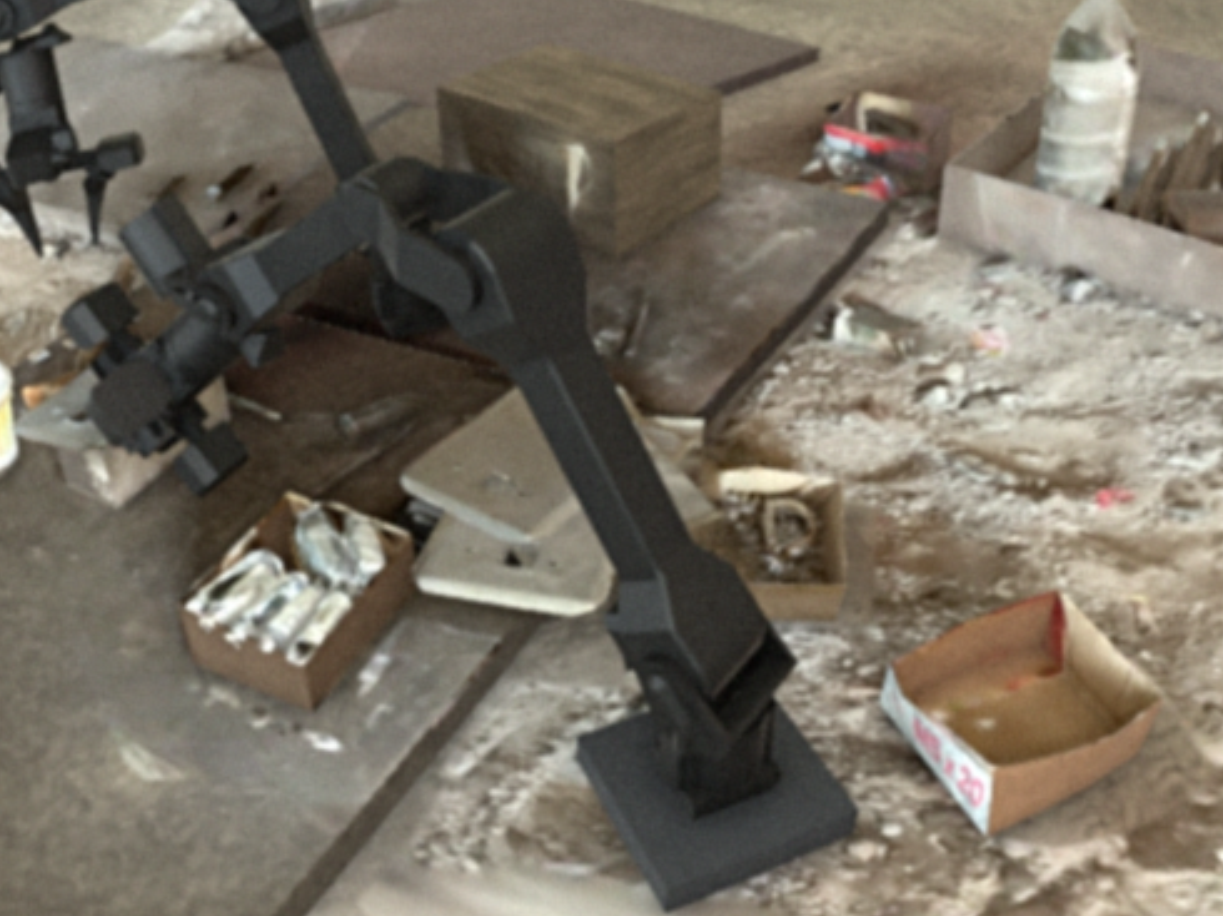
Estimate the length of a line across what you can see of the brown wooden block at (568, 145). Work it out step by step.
Actual size ≈ 35.1 cm
Endpoints: (436, 107), (720, 189)
Size in the image = sqrt((720 - 436)^2 + (189 - 107)^2) = 296 px
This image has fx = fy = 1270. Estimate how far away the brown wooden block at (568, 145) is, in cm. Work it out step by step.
Depth = focal length * actual size / size in the image = 1270 * 35.1 / 296 = 150.6 cm
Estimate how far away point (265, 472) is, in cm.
110.4
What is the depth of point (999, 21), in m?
2.159
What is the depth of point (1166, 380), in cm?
119.1
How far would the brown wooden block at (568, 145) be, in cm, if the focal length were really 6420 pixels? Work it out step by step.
Depth = focal length * actual size / size in the image = 6420 * 35.1 / 296 = 761.3 cm
